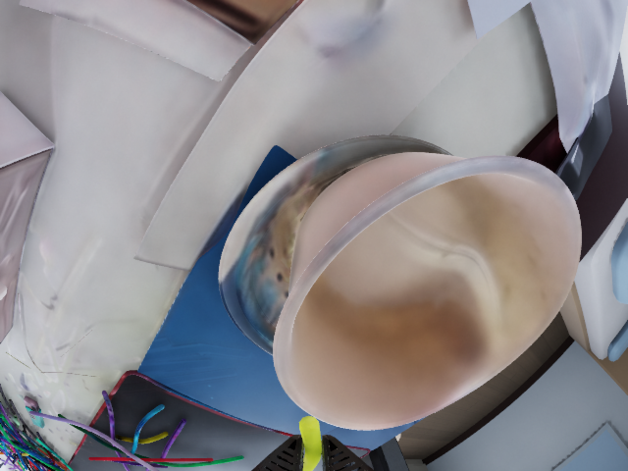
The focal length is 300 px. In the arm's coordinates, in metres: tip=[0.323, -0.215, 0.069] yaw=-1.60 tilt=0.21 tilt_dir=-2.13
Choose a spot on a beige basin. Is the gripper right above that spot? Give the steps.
Beige basin: at (386, 345)
Going straight down, the gripper lands at: (294, 348)
Offset right in the picture: about 0.073 m
Offset up in the picture: about -0.058 m
Picture right, in the arm's axes = (cos(yaw), sin(yaw)) = (cos(-1.60), sin(-1.60)) = (-0.029, -1.000)
Picture up, in the arm's axes = (-sin(yaw), cos(yaw)) = (1.000, -0.029)
Move = offset right * picture right + offset up * picture up = 0.073 * (-0.029, -1.000) + (-0.058) * (1.000, -0.029) = (-0.060, -0.071) m
Target = tip + move = (0.323, -0.215) + (-0.060, -0.071) = (0.263, -0.286) m
Length of the move = sqrt((-0.060)^2 + (-0.071)^2) = 0.093 m
Lined up (within 0.02 m)? 0.093 >= 0.02, so no
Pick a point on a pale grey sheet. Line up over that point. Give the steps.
Pale grey sheet: at (591, 52)
Going straight down, the gripper lands at: (294, 348)
Offset right in the picture: about 0.278 m
Offset up in the picture: about 0.192 m
Picture right, in the arm's axes = (cos(yaw), sin(yaw)) = (cos(-1.60), sin(-1.60)) = (-0.029, -1.000)
Picture up, in the arm's axes = (-sin(yaw), cos(yaw)) = (1.000, -0.029)
Move = offset right * picture right + offset up * picture up = 0.278 * (-0.029, -1.000) + 0.192 * (1.000, -0.029) = (0.184, -0.284) m
Target = tip + move = (0.323, -0.215) + (0.184, -0.284) = (0.507, -0.499) m
Length of the move = sqrt(0.184^2 + (-0.284)^2) = 0.338 m
Lined up before moving (within 0.02 m)? 0.338 >= 0.02, so no
